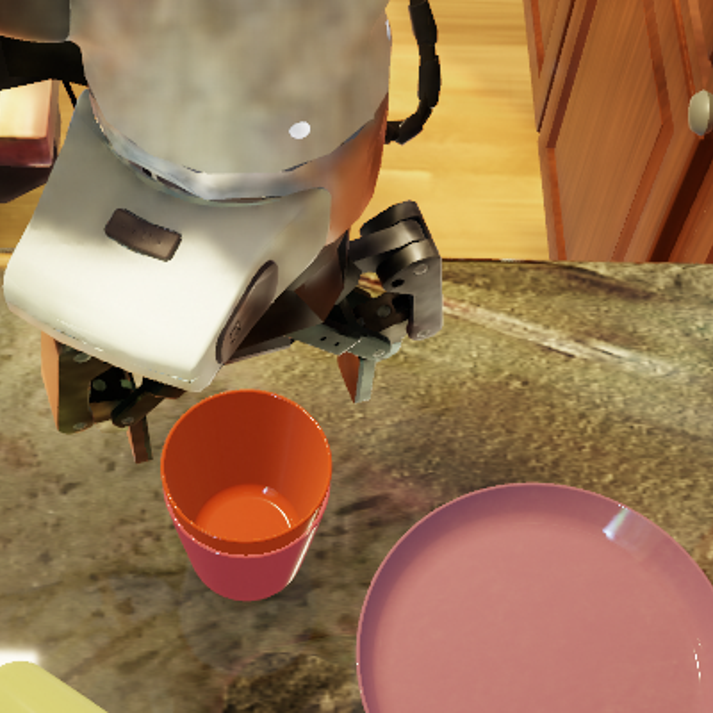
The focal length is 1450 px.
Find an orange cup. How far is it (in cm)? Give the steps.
Pixel: (255, 442)
Edge pixels: (164, 444), (324, 498)
Span in pixels = √((324 − 164)² + (498 − 444)²) = 169 px
Physical span ≈ 7.7 cm
Depth = focal length × physical span / span in pixels = 1450 × 7.7 / 169 = 66.1 cm
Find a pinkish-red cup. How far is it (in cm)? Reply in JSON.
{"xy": [220, 573], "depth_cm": 67.7}
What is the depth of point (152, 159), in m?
0.398
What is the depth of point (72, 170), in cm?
41.0
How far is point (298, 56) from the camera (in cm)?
35.7
